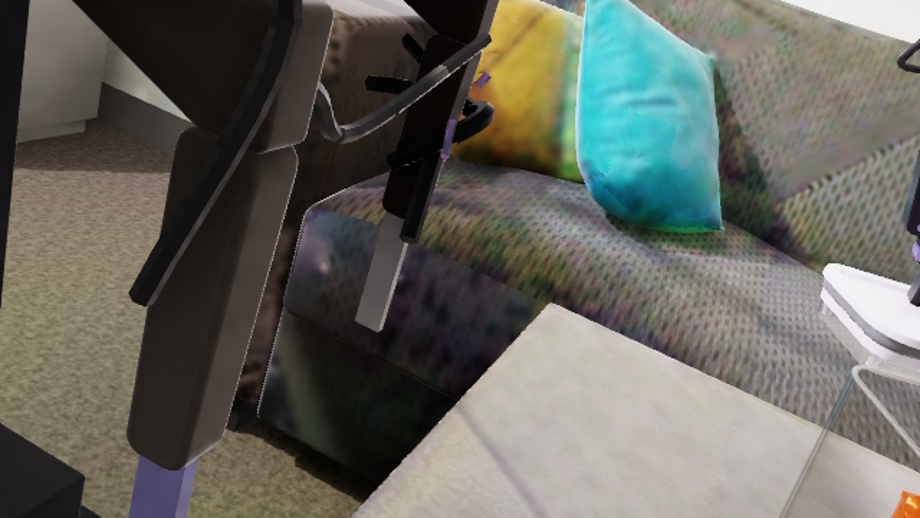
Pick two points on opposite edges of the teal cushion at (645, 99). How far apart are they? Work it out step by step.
True size ≈ 28.5 cm
Opposite edges: (641, 11), (651, 228)
Size in pixels = √((651 − 641)² + (228 − 11)²) = 217 px
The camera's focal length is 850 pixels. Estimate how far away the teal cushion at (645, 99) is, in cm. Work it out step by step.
Distance = focal length × true size / size in pixels = 850 × 28.5 / 217 = 111.6 cm
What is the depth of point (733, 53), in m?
1.270
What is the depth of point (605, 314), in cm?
89.3
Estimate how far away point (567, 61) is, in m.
1.198
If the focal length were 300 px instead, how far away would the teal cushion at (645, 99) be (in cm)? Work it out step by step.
Distance = focal length × true size / size in pixels = 300 × 28.5 / 217 = 39.4 cm
